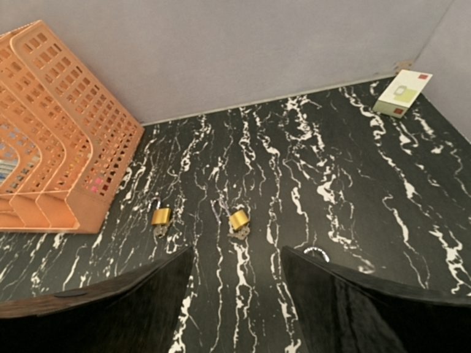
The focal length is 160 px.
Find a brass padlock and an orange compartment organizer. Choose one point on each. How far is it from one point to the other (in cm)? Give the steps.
Brass padlock: at (158, 217), depth ≈ 33.8 cm
Orange compartment organizer: at (56, 75), depth ≈ 38.0 cm
Difference in the image plane ≈ 40.7 cm
Depth difference = 38.0 − 33.8 = 4.2 cm
Straight-line distance = √(difference in the image plane² + depth difference²) = √(40.7² + 4.2²) = 40.9 cm
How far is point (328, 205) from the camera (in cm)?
28.8
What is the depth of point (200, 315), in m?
0.252
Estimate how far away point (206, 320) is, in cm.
24.7
